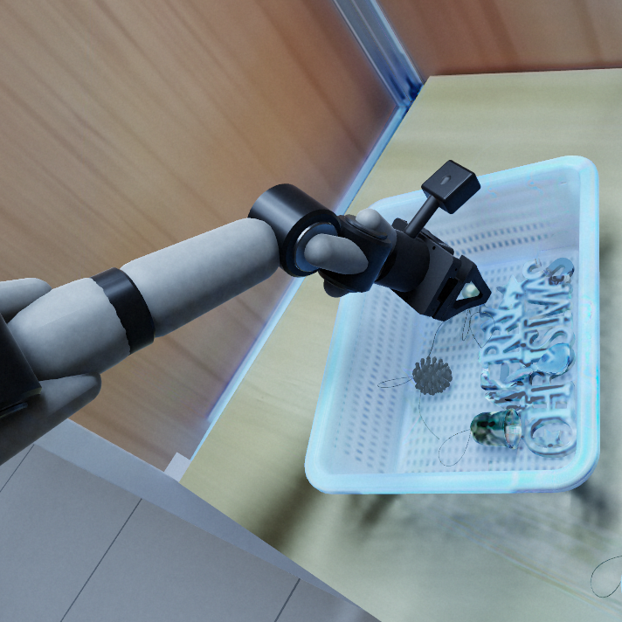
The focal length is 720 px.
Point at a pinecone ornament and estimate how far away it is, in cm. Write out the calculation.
Position in the image: (425, 381)
Endpoints: (418, 388), (443, 363)
Size in the image = √((443 - 418)² + (388 - 363)²) = 35 px
Actual size ≈ 3.7 cm
Distance from the camera = focal length × actual size / size in the image = 720 × 3.7 / 35 = 76.1 cm
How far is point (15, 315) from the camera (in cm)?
48.4
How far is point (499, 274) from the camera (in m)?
0.811
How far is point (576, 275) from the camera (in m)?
0.760
